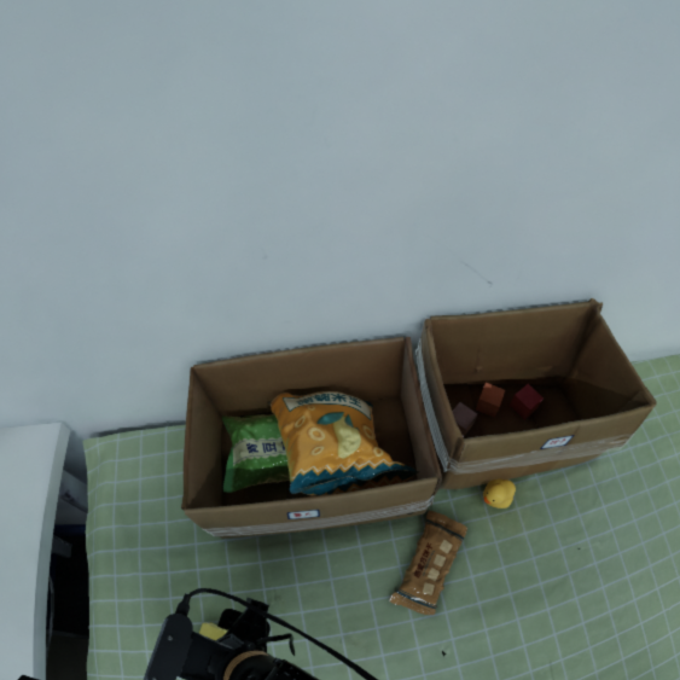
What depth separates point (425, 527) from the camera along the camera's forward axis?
1.823 ft

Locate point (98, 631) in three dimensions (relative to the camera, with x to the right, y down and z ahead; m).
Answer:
(-0.370, 0.421, 0.481)

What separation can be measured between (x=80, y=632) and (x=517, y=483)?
1.462m

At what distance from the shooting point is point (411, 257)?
1.638 feet

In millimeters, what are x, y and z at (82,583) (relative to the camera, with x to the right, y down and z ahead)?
(-912, 818, 1172)

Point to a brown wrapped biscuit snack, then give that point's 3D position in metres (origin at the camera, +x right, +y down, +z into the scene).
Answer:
[441, 533], at (0.138, 0.261, 0.544)

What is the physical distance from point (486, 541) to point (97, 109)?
68.4 centimetres

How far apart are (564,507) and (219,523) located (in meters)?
0.496

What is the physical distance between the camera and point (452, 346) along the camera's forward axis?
0.622m

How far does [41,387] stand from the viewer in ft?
1.973

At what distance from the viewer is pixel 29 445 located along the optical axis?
0.657 meters

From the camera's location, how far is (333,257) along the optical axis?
488mm

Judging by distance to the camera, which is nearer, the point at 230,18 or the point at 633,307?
the point at 230,18

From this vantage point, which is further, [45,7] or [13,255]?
[13,255]

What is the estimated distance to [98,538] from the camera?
0.573 meters

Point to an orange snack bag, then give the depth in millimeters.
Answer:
(327,458), 470 millimeters

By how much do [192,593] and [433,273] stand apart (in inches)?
17.22

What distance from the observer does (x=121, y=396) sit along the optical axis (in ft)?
2.138

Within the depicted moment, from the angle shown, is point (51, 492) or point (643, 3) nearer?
point (643, 3)
